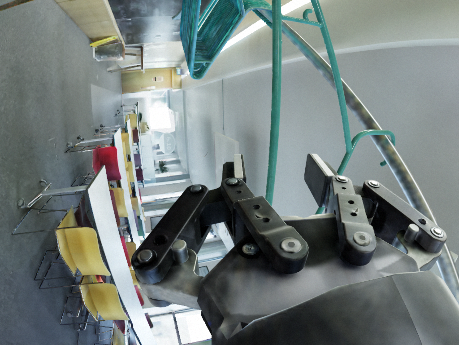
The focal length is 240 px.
How far apart are the fingertips and the green hanger at (317, 10)? Use m. Roughly is fine. Tell me briefly.
I estimate 0.17m.
Find how much the spot at (278, 125) is above or below the end effector axis, per the wrist camera. Use m. Roughly is fine. Tell me briefly.
Nudge it 0.01m up.
Do you know how far the fingertips are from the spot at (346, 142)? Use m. Roughly is fine. Tell me briefly.
Looks like 0.16m.
How far does the hand have to reach forward to get level with the spot at (278, 125)? Use m. Roughly is fine. Tell me briefly.
I'd say 0.07m.
What's the straight-line gap from fingertip to the spot at (360, 121)? Use m. Roughly is fine. Tell me briefly.
0.26m, roughly.
The spot at (278, 125) is to the right of the end effector, true?
Yep.
